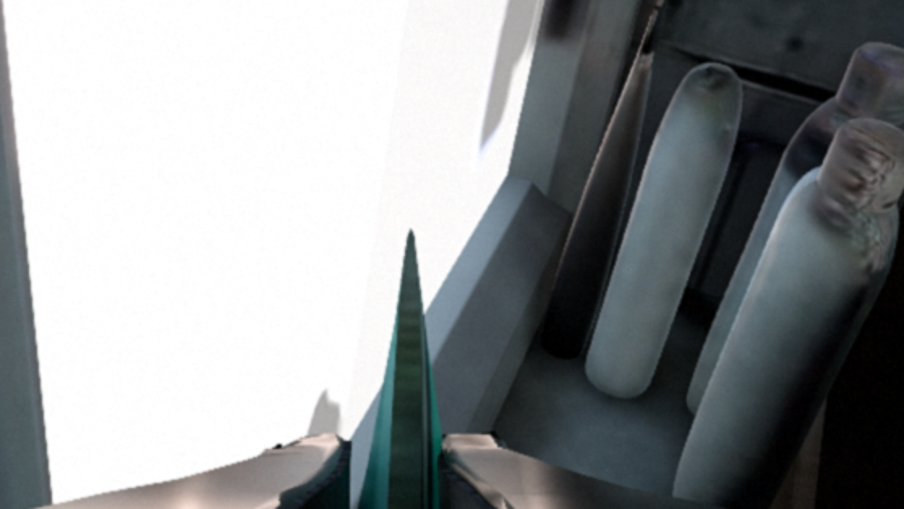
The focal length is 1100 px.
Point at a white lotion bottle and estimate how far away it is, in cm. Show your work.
Position in the image: (658, 278)
Endpoints: (630, 217), (701, 241)
Size in pixels = √((701 - 630)² + (241 - 217)²) = 75 px
Physical size ≈ 3.4 cm
Distance = focal length · physical size / size in pixels = 1100 · 3.4 / 75 = 49.9 cm
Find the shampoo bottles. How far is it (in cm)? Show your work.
Position in the image: (760, 438)
Endpoints: (745, 295), (854, 340)
Size in pixels = √((854 - 745)² + (340 - 295)²) = 118 px
Physical size ≈ 4.7 cm
Distance = focal length · physical size / size in pixels = 1100 · 4.7 / 118 = 43.8 cm
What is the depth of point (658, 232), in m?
0.51
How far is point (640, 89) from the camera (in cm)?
49.5
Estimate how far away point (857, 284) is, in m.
0.41
